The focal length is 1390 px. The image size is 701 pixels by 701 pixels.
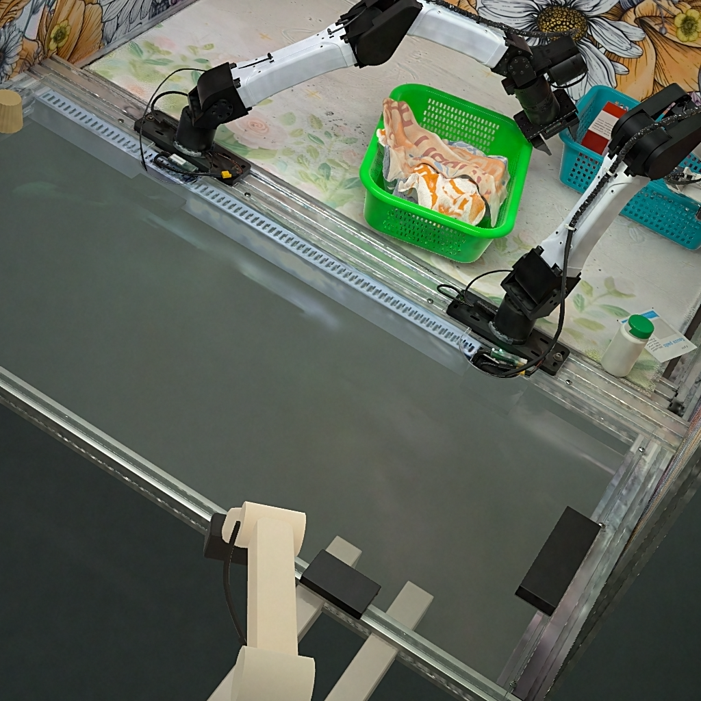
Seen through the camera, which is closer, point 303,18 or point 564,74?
point 564,74

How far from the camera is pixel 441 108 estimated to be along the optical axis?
2.49m

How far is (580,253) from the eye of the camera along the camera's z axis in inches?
82.25

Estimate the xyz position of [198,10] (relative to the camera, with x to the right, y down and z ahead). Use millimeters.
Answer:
(-289, -647, 2642)

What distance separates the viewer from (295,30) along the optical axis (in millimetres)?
2692

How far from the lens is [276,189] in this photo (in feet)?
7.61

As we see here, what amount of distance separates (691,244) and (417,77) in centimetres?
62.3

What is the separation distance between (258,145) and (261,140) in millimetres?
17

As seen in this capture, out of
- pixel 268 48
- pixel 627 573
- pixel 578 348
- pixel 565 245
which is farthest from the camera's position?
pixel 268 48

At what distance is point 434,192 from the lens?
7.503ft

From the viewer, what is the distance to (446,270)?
228.1 centimetres

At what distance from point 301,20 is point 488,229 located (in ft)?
2.46

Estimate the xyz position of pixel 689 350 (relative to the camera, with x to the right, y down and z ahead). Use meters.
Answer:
(0.563, 0.001, 2.306)

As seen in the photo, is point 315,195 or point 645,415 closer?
point 645,415

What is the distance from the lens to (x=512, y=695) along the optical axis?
170.6 centimetres

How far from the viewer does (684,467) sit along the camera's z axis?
5.776 ft

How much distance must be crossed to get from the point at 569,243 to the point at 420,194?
0.32 meters
